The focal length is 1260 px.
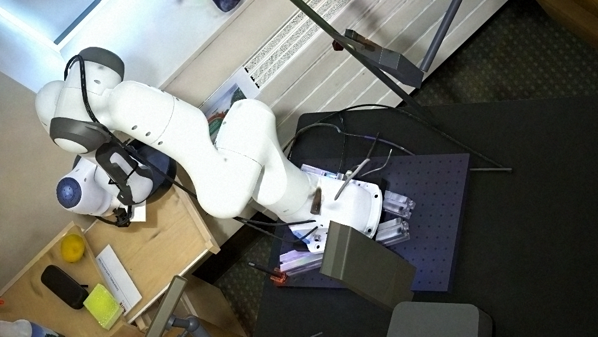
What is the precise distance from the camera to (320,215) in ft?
8.922

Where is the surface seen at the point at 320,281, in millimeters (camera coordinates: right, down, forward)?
(50, 255, 2846)

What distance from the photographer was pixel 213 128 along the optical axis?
3426 millimetres

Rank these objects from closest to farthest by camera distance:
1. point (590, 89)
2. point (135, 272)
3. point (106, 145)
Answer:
point (106, 145)
point (135, 272)
point (590, 89)

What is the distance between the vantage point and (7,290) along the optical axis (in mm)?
3454

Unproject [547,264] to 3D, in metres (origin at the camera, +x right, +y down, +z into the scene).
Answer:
(0.508, 0.196, 2.569)

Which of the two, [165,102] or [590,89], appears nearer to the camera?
[165,102]

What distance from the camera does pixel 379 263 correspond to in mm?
2613

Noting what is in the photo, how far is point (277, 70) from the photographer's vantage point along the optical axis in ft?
11.073

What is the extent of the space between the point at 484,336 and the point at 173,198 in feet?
3.542

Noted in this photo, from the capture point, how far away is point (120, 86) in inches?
96.08

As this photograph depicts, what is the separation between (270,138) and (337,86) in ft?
3.130

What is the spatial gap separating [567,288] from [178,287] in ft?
2.550

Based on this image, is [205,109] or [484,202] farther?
[205,109]

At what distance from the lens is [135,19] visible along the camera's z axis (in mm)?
3524

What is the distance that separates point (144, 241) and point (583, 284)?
124.9cm

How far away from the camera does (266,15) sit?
3387 millimetres
